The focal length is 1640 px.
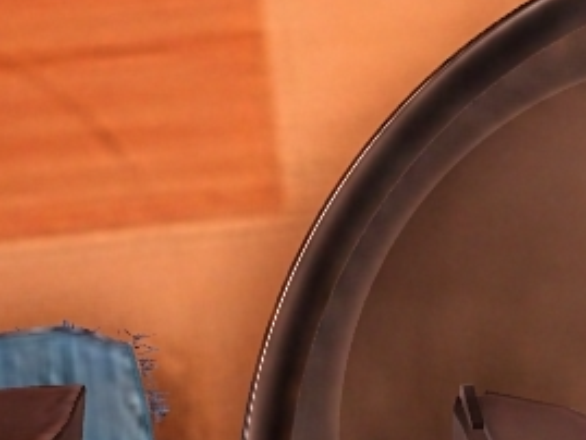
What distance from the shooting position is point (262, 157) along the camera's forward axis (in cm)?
16.4

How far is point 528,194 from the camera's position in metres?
0.164

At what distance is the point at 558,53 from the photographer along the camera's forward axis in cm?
16.2

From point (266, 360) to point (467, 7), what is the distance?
47mm

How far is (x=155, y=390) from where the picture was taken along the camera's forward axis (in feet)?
0.542

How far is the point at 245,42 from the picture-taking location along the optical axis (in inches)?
6.42

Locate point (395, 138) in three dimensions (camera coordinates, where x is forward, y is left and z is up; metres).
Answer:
(0.135, -0.008, 0.007)

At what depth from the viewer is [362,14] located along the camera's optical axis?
0.536 feet

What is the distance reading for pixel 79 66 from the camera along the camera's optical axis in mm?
162

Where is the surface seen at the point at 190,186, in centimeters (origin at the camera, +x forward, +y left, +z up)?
(16.4, 1.0, 0.3)

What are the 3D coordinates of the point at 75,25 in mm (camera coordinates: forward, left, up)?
(162, 22, 19)

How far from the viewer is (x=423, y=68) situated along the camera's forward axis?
0.164m

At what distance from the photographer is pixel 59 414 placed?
0.132m
